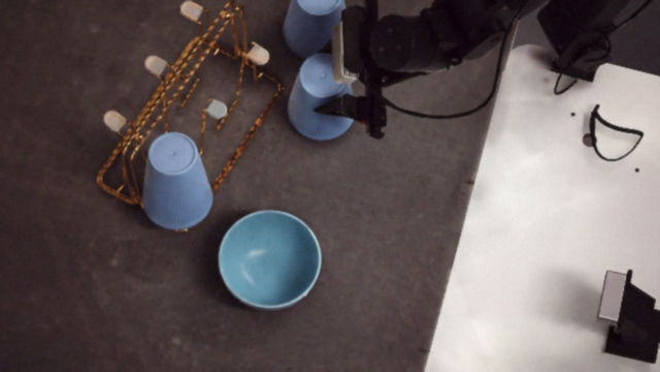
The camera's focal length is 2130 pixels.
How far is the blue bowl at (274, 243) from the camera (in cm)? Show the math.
Actual size ≈ 11.9 cm
Opposite edges: (218, 259), (320, 259)
Apparent size = 320 − 218 = 102 px
Distance = focal length × actual size / apparent size = 2130 × 11.9 / 102 = 248.5 cm
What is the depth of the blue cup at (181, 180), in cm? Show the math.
Actual size ≈ 7.5 cm
Opposite edges: (144, 180), (208, 180)
Apparent size = 208 − 144 = 64 px
Distance = focal length × actual size / apparent size = 2130 × 7.5 / 64 = 249.6 cm
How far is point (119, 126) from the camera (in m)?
2.449
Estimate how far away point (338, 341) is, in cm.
251.9
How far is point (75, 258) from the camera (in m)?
2.543
